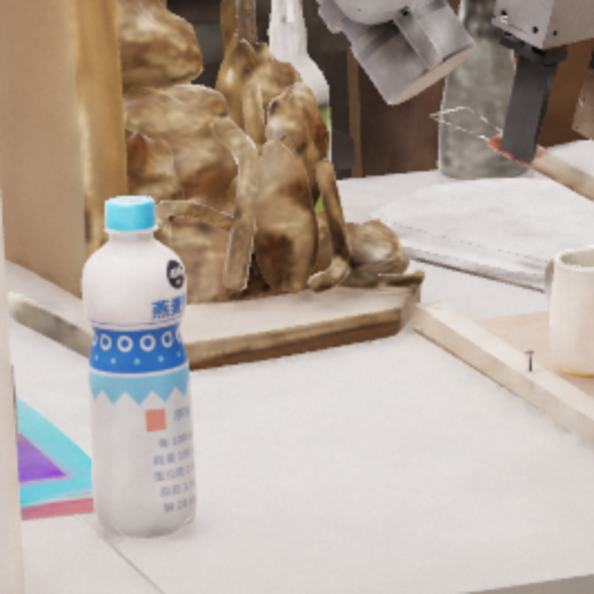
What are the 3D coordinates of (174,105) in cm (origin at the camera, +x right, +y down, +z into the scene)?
(-9.3, -14.5, 270.3)

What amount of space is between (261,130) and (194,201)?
0.084m

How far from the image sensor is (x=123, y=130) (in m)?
2.642

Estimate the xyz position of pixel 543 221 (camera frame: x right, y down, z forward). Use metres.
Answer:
(0.202, -0.062, 2.896)

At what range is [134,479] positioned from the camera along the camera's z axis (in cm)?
213.2

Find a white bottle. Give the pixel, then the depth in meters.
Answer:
(141, 292), 2.106 meters

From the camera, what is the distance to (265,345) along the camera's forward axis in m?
2.558

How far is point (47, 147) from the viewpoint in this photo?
269.6 cm

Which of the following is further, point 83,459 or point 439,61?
point 83,459

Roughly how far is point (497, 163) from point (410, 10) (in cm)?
122.2

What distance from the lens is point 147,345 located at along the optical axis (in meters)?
2.119

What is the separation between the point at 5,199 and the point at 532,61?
64.7 cm

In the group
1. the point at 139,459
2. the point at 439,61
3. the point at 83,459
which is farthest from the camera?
the point at 83,459

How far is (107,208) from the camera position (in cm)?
211.9

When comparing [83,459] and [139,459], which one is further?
[83,459]

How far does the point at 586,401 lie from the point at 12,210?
2.064 ft

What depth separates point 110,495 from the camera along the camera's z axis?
214.1cm

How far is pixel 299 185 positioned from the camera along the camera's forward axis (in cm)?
263.1
